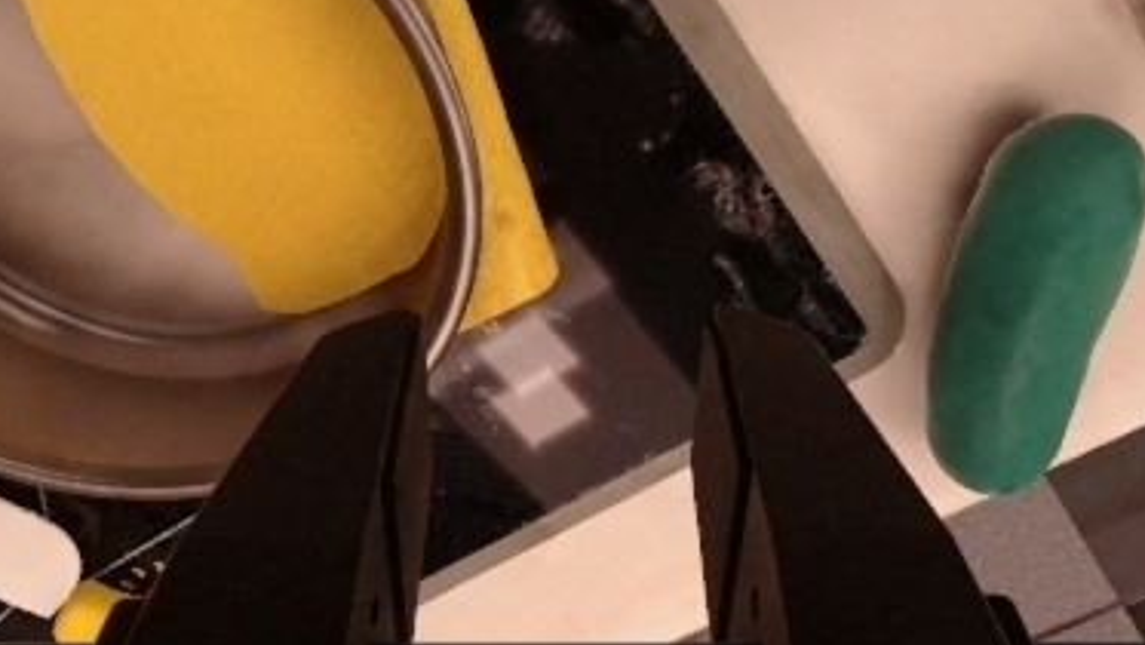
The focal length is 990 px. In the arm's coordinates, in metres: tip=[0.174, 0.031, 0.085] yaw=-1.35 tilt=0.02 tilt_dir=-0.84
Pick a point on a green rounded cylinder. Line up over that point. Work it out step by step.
Green rounded cylinder: pixel (1066, 222)
Where the gripper would land: (563, 181)
Gap right in the image ~ 0.072 m
Gap up in the image ~ 0.002 m
Image right, in the arm's axes = (cos(yaw), sin(yaw)) = (cos(-1.35), sin(-1.35)) = (0.219, -0.976)
Image up, in the arm's axes = (-sin(yaw), cos(yaw)) = (0.976, 0.219)
Move = gap right * image right + gap up * image up = 0.072 * (0.219, -0.976) + 0.002 * (0.976, 0.219) = (0.018, -0.070) m
Goal = tip + move = (0.174, 0.031) + (0.018, -0.070) = (0.192, -0.039) m
Distance to move = sqrt(0.018**2 + (-0.070)**2) = 0.072 m
Lined up to begin with (within 0.02 m)? 0.072 >= 0.02, so no
